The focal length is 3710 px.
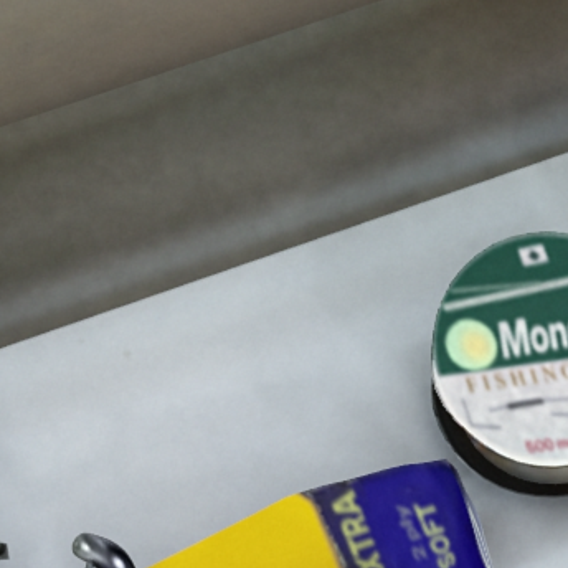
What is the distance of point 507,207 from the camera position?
4.058ft

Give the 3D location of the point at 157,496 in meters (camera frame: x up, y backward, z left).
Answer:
(-0.070, -1.224, 0.042)

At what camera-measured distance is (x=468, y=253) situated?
1.235 meters

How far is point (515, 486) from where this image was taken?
1210mm

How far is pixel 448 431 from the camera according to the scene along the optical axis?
47.88 inches

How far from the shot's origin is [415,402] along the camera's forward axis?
1224 millimetres

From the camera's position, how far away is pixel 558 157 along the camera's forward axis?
124.0 cm

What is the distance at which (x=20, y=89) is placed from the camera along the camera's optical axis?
1232 millimetres

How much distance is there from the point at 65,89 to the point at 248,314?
0.098 metres

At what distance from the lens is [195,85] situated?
4.134 feet

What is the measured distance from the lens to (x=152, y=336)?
123.7 cm

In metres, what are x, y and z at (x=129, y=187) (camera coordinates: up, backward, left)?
(0.033, -1.254, 0.052)

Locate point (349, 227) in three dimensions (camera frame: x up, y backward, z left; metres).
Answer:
(0.019, -1.244, -0.022)
